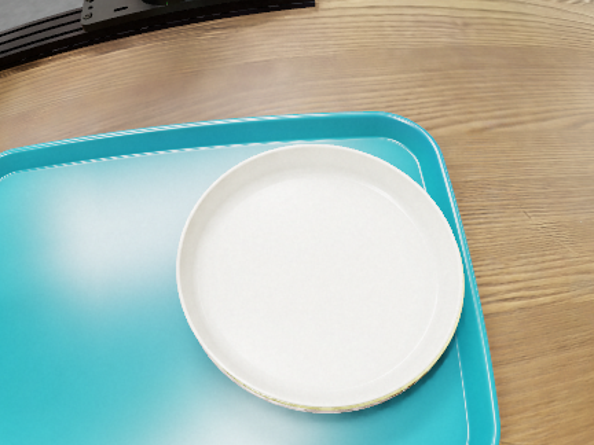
**Question:** Looking at this photo, is the point at (514, 394) farther from the camera than the point at (189, 164)?
**Answer:** No.

**Question:** Is the point at (387, 2) nearer to the point the photo was taken from than the point at (593, 416)?
**Answer:** No.

**Question:** Please tell me whether the point at (25, 227) or the point at (385, 366) is farther from the camera.
**Answer:** The point at (25, 227).

**Question:** Depth estimate for the white plate at (292, 268), please. Answer in cm.
**Answer:** 34.0 cm.

**Question:** In three-dimensional space, how far apart are the point at (385, 366) and the white plate at (292, 268) in cm?
**Answer:** 8.8 cm.

**Question:** If you stretched a string from the point at (530, 313) straight to the point at (25, 227), how long would it be in cm?
**Answer:** 39.8 cm.

**Question:** Can you tell how far the point at (530, 313) is from the camera in cm?
**Answer:** 34.9 cm.

**Question:** In the actual world, the point at (189, 164) is how far from the point at (387, 2) in cm?
**Answer:** 30.9 cm.

